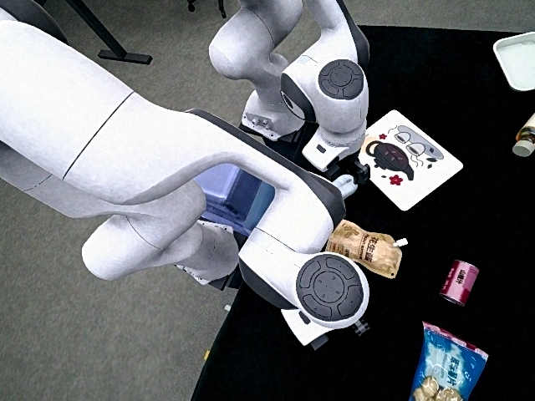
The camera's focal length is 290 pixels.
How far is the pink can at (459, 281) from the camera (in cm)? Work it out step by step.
Actual size ≈ 9.5 cm
Endpoints: (451, 301), (467, 263)
Size in pixels = √((467 − 451)² + (301 − 263)²) = 41 px
Distance from the camera = focal length × actual size / size in pixels = 290 × 9.5 / 41 = 67.2 cm
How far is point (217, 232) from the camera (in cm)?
77.8
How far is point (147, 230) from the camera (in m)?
0.504
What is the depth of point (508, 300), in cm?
64.7
